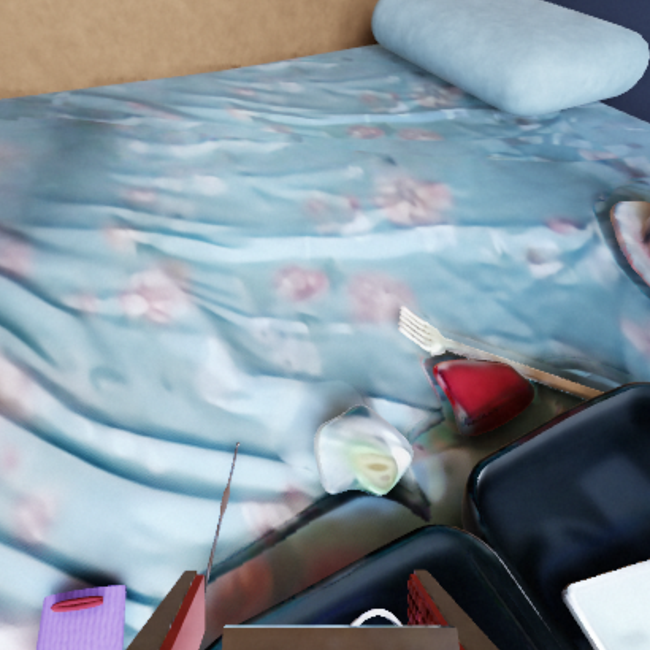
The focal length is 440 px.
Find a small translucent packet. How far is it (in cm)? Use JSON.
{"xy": [344, 463], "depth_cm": 36.8}
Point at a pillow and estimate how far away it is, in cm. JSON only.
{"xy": [592, 64], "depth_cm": 78.1}
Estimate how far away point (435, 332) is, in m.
0.49
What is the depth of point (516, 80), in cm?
78.1
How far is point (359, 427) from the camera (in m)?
0.39
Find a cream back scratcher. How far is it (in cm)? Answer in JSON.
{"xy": [441, 344], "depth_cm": 47.3}
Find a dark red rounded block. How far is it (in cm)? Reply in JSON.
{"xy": [497, 382], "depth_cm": 42.7}
